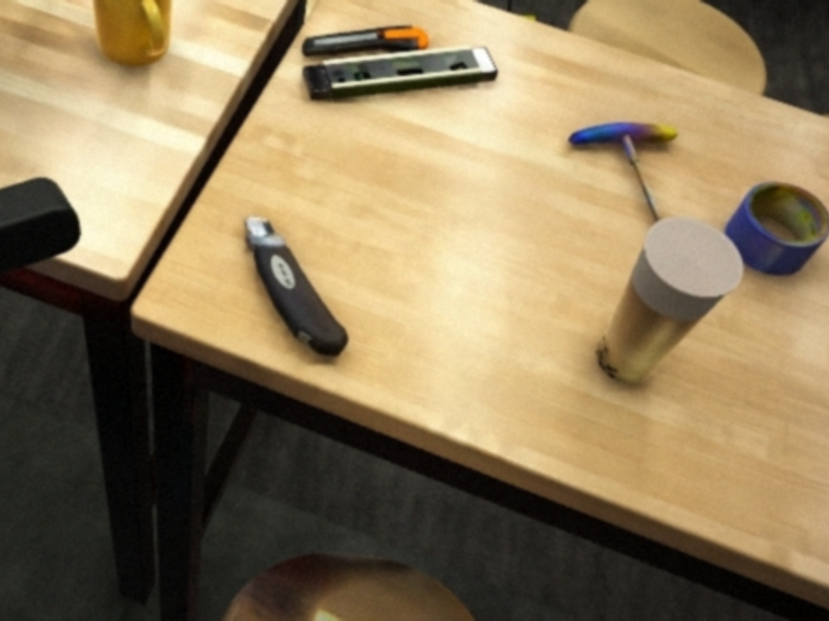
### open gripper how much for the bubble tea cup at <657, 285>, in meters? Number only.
0.072

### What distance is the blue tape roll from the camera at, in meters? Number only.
1.095

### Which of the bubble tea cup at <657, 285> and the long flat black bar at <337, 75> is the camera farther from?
long flat black bar

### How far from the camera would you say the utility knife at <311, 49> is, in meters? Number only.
1.186

